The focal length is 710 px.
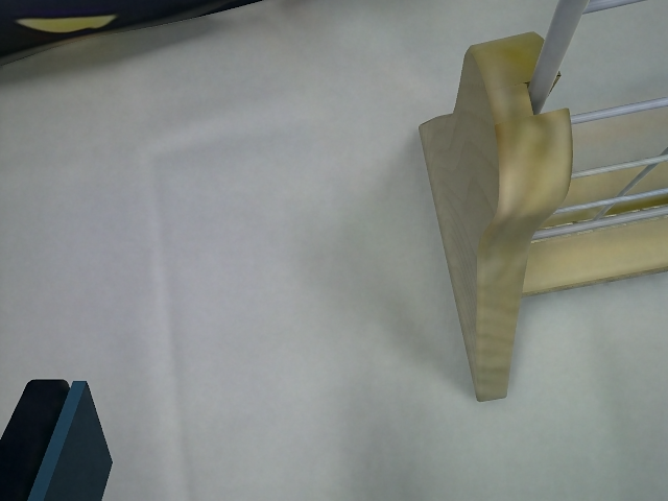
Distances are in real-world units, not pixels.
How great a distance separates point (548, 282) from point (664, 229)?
5.0 centimetres

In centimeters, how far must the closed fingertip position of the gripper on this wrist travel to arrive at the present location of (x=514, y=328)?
12.3

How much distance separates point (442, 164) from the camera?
23.5 centimetres

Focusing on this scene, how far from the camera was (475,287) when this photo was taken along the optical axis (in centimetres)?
19.7

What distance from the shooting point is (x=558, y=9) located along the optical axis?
93 mm

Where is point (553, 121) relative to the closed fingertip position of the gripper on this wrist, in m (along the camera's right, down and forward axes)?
(0.026, -0.049, 0.009)

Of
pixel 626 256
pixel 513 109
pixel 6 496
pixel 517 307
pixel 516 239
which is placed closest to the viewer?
pixel 6 496

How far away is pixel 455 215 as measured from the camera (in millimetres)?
222

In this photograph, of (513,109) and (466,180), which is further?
(466,180)

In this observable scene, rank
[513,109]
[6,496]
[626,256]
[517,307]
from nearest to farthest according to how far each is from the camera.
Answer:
[6,496]
[513,109]
[517,307]
[626,256]

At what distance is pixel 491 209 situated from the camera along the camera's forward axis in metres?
0.135

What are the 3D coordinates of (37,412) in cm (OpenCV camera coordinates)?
(-4.2, 2.3, 10.0)

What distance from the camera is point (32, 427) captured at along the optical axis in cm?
9.8

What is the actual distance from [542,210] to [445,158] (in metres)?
0.090

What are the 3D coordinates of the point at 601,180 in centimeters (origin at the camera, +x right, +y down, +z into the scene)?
(10.9, -2.9, 28.9)

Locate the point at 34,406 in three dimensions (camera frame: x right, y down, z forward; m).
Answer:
(-0.043, 0.022, 0.101)

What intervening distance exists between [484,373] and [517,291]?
7.7 cm

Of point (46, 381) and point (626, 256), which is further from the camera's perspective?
point (626, 256)

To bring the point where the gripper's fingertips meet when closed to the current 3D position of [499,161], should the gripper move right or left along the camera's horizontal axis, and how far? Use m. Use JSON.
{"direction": "right", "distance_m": 0.018}

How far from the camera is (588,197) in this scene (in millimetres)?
288

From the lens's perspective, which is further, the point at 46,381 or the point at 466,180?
the point at 466,180

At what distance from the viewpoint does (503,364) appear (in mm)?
258

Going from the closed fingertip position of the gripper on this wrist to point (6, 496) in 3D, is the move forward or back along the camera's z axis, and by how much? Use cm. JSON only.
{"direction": "back", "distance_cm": 2.1}

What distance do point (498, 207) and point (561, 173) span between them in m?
0.012

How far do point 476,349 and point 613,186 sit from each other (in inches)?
3.94

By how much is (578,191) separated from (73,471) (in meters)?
0.241

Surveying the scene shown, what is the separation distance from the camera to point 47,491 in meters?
0.090
